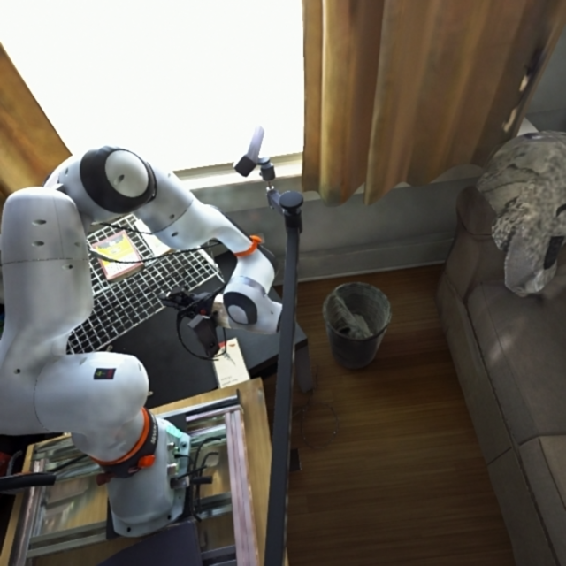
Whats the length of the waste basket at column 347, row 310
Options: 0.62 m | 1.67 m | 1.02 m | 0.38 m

0.38 m

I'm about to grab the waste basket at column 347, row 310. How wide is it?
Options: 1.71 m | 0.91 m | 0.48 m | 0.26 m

0.26 m

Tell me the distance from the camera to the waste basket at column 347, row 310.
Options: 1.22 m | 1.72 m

1.72 m

